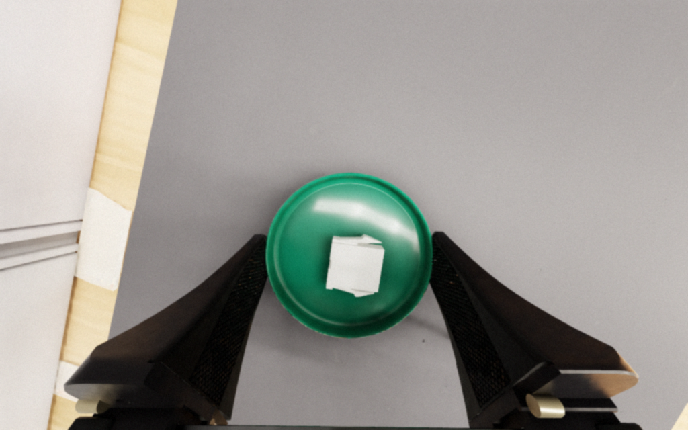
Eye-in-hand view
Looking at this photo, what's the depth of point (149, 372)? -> Somewhere near 5.1 cm.
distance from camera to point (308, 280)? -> The depth is 12.1 cm.
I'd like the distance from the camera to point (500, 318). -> Depth: 6.6 cm.
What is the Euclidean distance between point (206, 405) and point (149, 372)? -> Best guess: 3.2 cm.
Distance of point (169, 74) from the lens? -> The depth is 13.5 cm.
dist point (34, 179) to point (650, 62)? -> About 34.7 cm apart.
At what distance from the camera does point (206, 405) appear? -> 7.1 cm or so.
